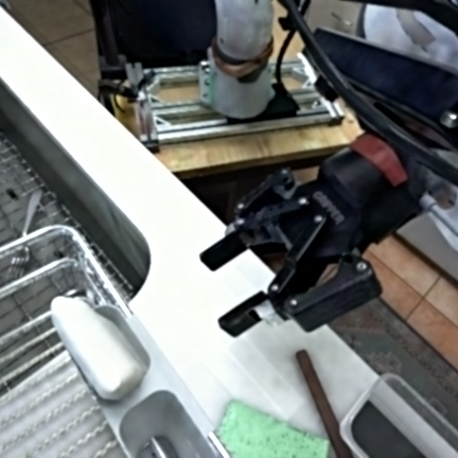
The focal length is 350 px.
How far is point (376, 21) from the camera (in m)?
0.290
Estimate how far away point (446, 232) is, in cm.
27.8
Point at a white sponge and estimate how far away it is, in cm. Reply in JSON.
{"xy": [110, 350], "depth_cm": 23.1}
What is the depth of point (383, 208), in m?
0.228
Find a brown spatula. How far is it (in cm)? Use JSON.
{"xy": [310, 375], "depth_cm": 37.7}
